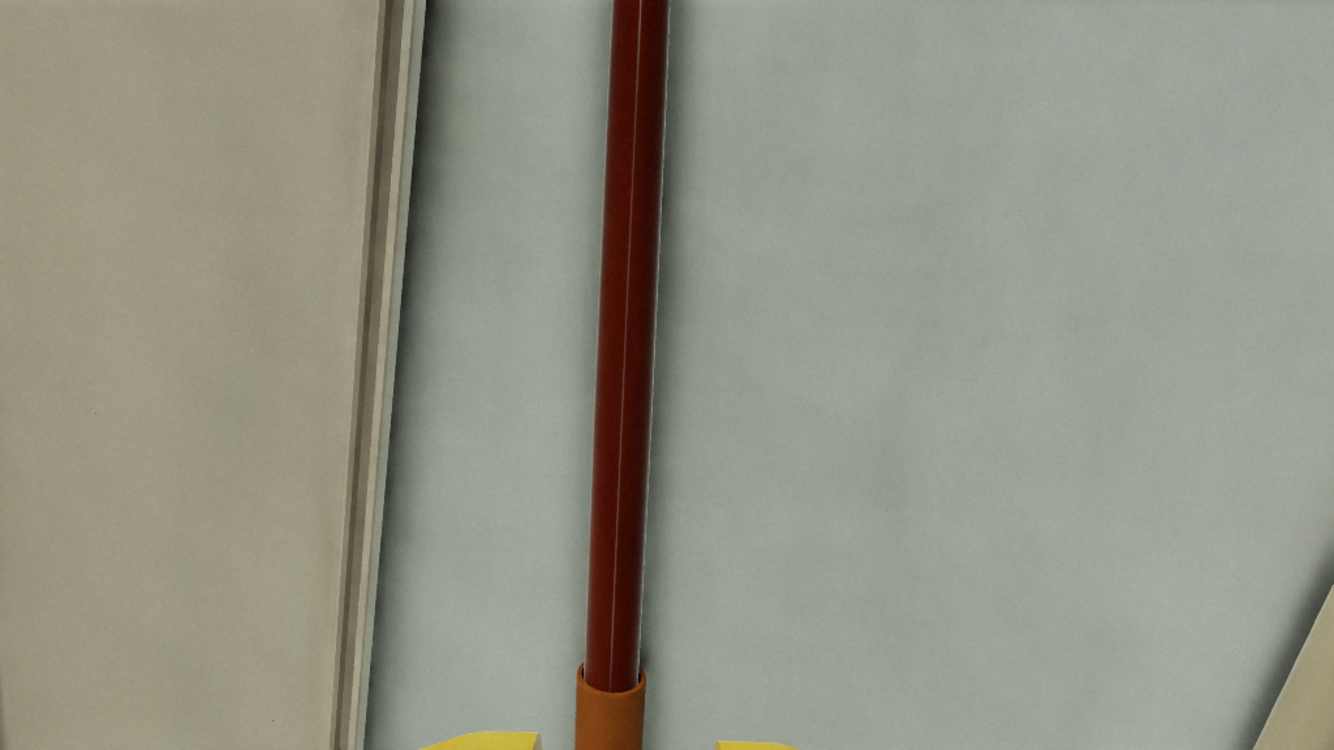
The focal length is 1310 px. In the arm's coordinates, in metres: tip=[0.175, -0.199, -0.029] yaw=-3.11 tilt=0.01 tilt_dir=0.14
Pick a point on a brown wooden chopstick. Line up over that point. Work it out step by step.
Brown wooden chopstick: at (637, 160)
Going straight down, the gripper lands at: (643, 381)
Offset right in the picture ≈ -0.001 m
Offset up in the picture ≈ 0.027 m
Picture right, in the arm's axes = (cos(yaw), sin(yaw)) = (cos(-3.11), sin(-3.11)) = (-1.000, -0.032)
Picture up, in the arm's axes = (-sin(yaw), cos(yaw)) = (0.032, -1.000)
Move = offset right × picture right + offset up × picture up = -0.001 × (-1.000, -0.032) + 0.027 × (0.032, -1.000) = (0.002, -0.027) m
New position = tip + move = (0.175, -0.199) + (0.002, -0.027) = (0.177, -0.226) m
Length of the move = √(0.002² + (-0.027)²) = 0.027 m
Lined up before the move (within 0.02 m)? 0.027 ≥ 0.02, so no
